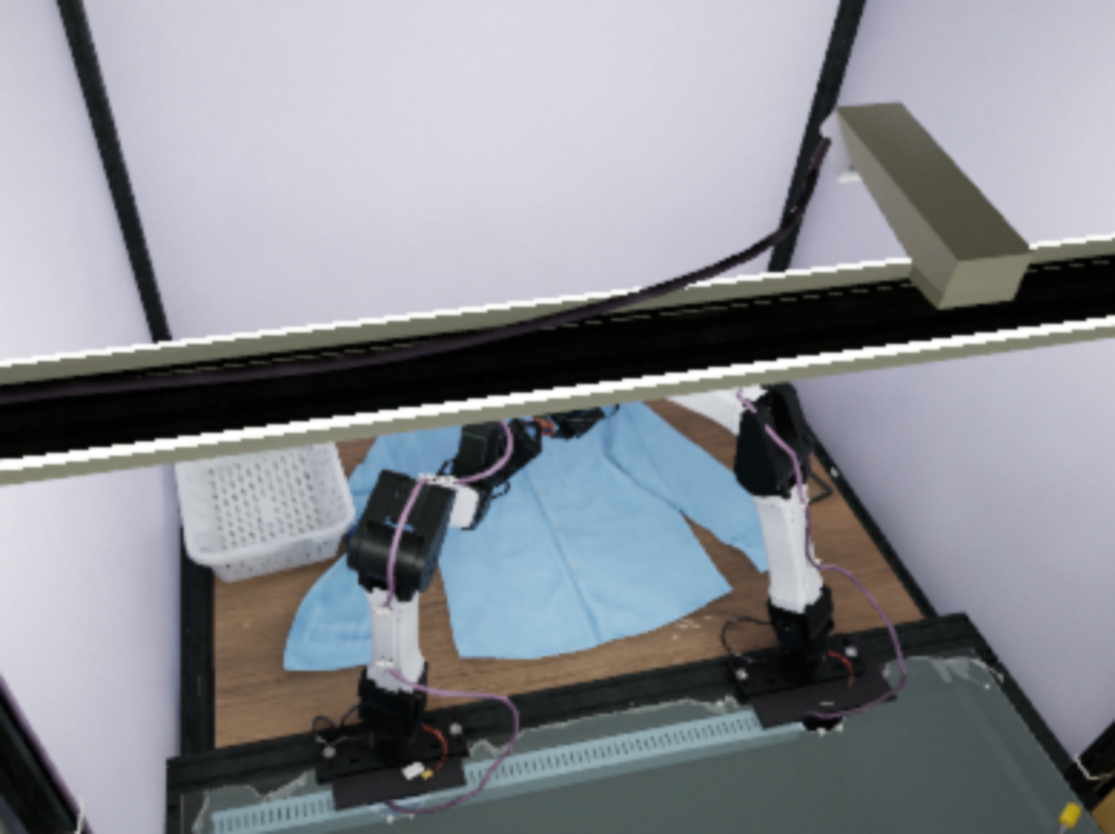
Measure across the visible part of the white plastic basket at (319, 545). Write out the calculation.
True span ≈ 26.7 cm
Edges: (183, 525), (352, 502)
Span in pixels = sqrt((352 - 183)^2 + (525 - 502)^2) = 171 px
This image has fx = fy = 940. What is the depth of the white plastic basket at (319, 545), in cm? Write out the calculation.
Depth = focal length * true span / span in pixels = 940 * 26.7 / 171 = 146.8 cm
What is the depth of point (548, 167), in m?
1.65
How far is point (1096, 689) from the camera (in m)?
1.26
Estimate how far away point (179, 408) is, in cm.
45.4
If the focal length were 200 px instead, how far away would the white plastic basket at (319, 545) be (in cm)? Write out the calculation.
Depth = focal length * true span / span in pixels = 200 * 26.7 / 171 = 31.2 cm
